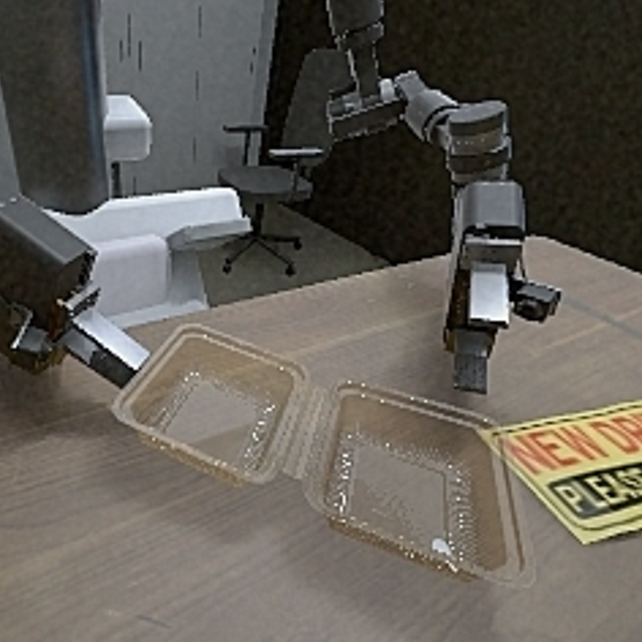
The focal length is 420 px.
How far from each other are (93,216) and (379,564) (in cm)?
61.8

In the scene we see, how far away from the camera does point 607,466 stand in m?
0.439

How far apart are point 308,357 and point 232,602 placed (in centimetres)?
24.9

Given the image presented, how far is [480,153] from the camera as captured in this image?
1.743 feet

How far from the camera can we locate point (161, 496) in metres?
0.292

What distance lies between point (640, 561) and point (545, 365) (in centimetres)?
21.8

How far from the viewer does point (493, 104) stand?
1.728 feet

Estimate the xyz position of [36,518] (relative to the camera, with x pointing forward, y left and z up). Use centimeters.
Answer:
(24.9, 20.1, -13.6)

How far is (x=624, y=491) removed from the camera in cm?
42.0

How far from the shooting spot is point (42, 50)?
451mm

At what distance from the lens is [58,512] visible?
0.257m

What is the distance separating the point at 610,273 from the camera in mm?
834

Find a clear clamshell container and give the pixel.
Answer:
(442, 510)

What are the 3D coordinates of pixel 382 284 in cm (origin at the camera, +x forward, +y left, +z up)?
(64.3, -5.7, 5.7)
